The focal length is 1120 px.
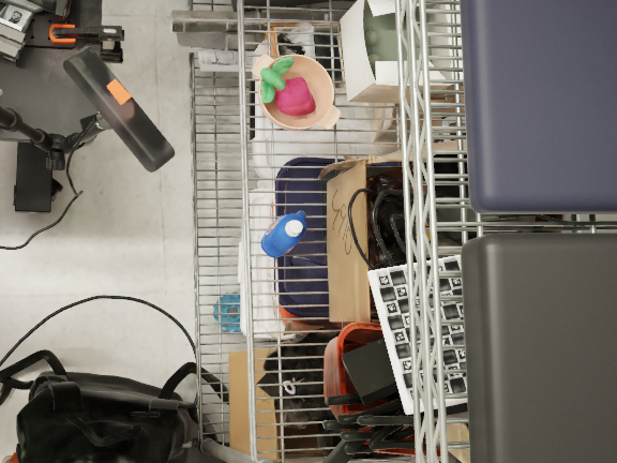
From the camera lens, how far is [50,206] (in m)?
2.327

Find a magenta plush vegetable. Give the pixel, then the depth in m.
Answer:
[296,94], 1.749 m

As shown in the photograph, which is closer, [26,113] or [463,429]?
[463,429]

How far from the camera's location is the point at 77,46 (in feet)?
5.569

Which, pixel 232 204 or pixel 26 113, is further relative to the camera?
pixel 232 204

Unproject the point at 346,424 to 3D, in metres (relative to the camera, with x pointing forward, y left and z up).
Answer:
(1.494, -0.050, -0.257)

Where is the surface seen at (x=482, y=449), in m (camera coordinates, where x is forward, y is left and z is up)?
(0.873, -0.135, -0.169)

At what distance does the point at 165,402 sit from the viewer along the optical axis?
2081 millimetres

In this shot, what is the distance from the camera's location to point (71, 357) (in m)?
2.388

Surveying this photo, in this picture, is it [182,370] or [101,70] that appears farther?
[182,370]

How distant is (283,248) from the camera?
169.0 cm

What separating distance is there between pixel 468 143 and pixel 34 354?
1.589 metres

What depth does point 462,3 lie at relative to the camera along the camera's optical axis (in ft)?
3.083

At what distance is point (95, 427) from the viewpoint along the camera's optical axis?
202.1cm

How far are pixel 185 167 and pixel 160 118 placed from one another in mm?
123

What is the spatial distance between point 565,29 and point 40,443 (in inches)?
55.46

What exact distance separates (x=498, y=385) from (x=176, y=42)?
1.808m

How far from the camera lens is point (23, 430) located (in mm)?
2044
